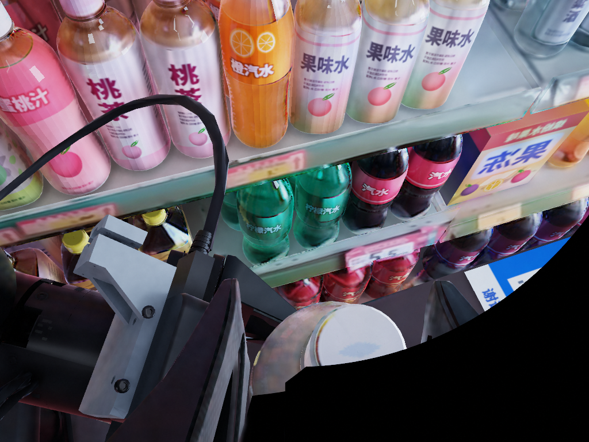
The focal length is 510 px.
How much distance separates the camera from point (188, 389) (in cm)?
8.2

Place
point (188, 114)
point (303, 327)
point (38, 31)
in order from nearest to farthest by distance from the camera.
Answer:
point (303, 327) < point (38, 31) < point (188, 114)

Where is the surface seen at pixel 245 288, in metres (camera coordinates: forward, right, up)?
(0.243, -0.024, -0.032)

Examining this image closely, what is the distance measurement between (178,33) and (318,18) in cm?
12.0

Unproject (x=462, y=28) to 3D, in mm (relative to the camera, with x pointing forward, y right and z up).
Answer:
(480, 159, 182)

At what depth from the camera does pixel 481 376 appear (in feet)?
0.056

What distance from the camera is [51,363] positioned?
217mm

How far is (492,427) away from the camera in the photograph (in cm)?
1.8

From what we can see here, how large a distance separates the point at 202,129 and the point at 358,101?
0.170 m

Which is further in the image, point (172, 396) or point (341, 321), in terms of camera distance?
point (341, 321)

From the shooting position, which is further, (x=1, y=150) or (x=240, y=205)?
(x=240, y=205)

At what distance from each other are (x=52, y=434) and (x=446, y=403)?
1.982 feet

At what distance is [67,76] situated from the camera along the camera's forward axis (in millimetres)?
419

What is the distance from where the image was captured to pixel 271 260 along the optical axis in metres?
0.851

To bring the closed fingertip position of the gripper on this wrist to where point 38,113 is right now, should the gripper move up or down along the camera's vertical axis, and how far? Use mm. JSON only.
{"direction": "up", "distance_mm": 105}

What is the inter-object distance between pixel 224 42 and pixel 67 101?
140 mm

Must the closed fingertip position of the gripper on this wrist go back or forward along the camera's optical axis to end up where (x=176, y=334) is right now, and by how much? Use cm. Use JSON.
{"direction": "forward", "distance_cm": 4.1}

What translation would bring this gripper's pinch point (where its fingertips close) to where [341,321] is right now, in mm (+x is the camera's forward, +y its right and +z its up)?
(41, 6, -13)

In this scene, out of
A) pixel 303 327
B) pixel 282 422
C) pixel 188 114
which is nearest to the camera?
pixel 282 422

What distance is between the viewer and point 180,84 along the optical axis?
17.23 inches

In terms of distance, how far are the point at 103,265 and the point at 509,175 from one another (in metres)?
0.897

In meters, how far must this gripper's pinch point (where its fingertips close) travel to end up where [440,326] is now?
0.026

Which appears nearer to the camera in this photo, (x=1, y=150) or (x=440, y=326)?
(x=440, y=326)

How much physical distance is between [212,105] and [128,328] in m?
0.336

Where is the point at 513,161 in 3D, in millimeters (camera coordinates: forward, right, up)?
(879, 380, 103)

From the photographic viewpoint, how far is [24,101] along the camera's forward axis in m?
0.388

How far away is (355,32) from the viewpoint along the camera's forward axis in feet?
1.453
